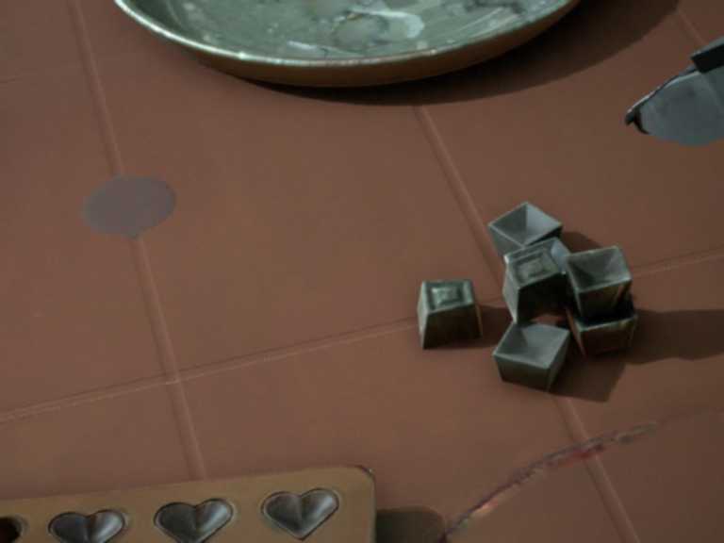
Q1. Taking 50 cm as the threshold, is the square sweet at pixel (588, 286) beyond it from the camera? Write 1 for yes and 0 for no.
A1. 1

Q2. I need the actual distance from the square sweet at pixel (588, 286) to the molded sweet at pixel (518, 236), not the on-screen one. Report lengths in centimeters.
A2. The distance is about 6.4 cm.

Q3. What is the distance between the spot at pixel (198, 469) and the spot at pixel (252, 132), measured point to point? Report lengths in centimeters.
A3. Straight line: 22.7 cm.

